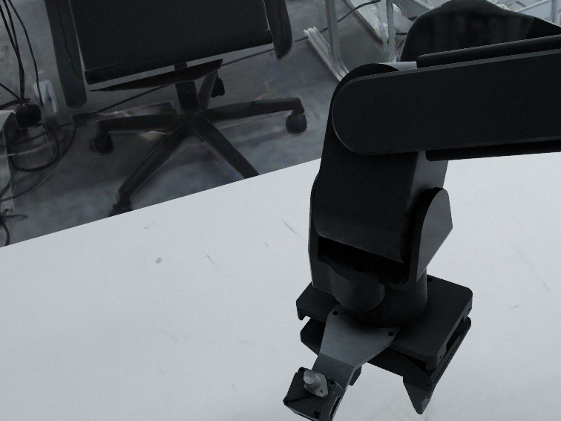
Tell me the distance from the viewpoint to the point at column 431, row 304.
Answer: About 55.2 centimetres
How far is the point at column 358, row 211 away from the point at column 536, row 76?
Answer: About 12.7 centimetres
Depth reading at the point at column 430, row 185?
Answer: About 49.5 centimetres
